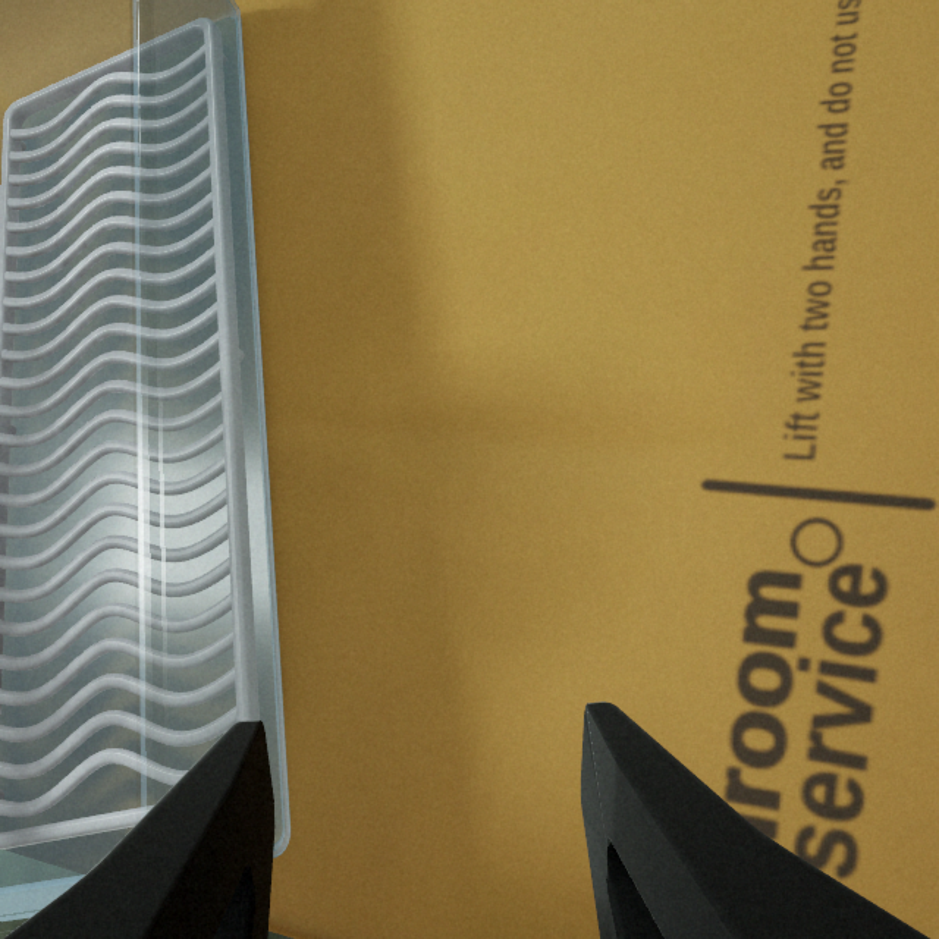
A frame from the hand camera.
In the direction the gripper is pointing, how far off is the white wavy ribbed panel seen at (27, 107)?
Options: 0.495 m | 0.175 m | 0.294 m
0.294 m
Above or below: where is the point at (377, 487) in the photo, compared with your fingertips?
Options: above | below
above
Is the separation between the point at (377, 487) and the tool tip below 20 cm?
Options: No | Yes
Yes
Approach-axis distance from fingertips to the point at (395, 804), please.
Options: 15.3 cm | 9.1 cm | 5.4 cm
9.1 cm
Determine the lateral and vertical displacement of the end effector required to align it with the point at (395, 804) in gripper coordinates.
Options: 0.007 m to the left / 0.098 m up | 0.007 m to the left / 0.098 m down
0.007 m to the left / 0.098 m down
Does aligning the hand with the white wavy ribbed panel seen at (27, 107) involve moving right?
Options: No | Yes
No
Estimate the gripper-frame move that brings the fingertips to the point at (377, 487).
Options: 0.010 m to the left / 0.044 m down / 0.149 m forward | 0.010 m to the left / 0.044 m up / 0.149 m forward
0.010 m to the left / 0.044 m down / 0.149 m forward
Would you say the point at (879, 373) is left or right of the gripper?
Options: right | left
right
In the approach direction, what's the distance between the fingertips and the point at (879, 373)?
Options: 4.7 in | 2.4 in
4.7 in
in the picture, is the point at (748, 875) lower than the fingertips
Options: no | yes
yes
